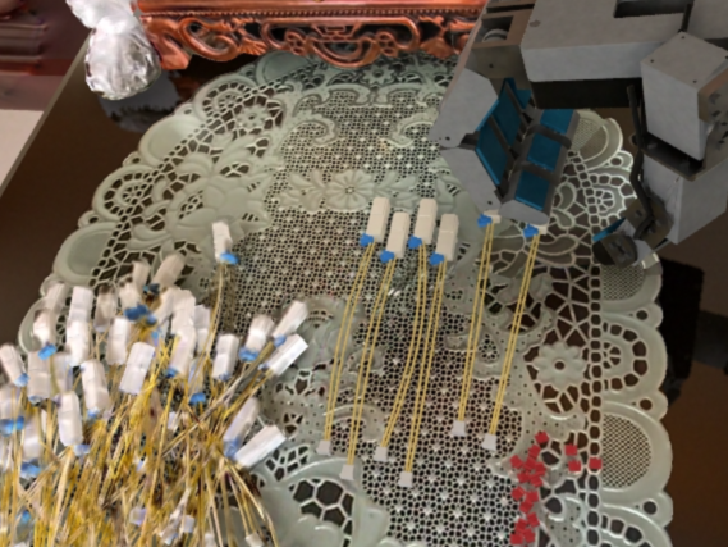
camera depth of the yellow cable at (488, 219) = 46.8 centimetres.
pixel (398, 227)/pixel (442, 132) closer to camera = Pixel (442, 132).
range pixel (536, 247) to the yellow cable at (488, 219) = 3.8 centimetres.
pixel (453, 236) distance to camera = 46.3 centimetres.
